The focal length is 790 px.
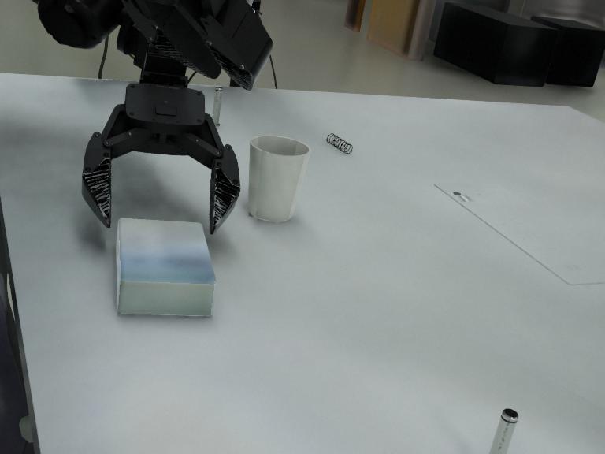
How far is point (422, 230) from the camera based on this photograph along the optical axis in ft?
3.07

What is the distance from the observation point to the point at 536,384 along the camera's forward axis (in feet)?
2.19

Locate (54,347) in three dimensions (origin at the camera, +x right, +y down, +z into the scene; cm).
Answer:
(-18.8, 9.2, 60.2)

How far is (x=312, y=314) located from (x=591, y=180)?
70.6 centimetres

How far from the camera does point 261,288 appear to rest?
0.74 metres

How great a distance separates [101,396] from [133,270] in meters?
0.13

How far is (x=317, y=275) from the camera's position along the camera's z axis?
78.5 centimetres

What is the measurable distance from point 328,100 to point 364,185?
42.2cm

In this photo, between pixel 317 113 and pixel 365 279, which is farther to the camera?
pixel 317 113

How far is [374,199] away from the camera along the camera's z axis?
1008mm

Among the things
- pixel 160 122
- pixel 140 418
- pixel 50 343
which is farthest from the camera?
pixel 160 122

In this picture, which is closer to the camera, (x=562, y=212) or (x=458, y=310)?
(x=458, y=310)

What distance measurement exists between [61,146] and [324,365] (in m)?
0.52

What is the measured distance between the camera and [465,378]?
65.6 cm

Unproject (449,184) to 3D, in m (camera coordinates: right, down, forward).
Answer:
(0.204, -0.059, 1.101)

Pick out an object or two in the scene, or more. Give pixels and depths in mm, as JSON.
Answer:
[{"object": "pin", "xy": [511, 416], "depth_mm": 516}, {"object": "small white cup", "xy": [274, 158], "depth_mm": 849}]

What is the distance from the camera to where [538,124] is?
5.010ft

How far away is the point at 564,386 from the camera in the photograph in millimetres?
670
